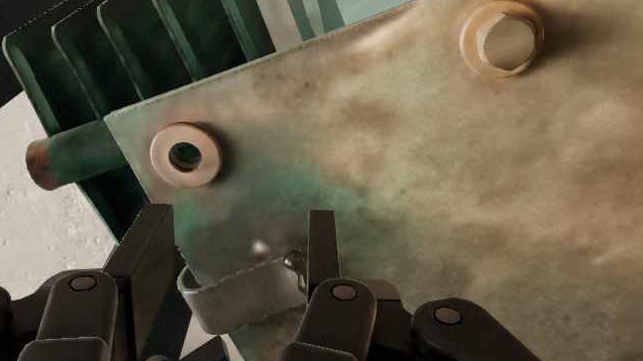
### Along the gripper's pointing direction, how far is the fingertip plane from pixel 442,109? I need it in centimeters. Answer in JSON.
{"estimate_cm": 4.0}

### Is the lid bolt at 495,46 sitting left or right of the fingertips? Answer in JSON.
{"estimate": "right"}

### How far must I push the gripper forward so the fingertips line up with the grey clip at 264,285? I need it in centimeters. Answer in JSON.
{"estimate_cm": 4.5}

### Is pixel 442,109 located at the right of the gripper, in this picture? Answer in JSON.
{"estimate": true}

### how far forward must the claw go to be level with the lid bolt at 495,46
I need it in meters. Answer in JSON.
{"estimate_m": 0.029}

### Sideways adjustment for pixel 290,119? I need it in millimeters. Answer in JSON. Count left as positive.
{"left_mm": -11}

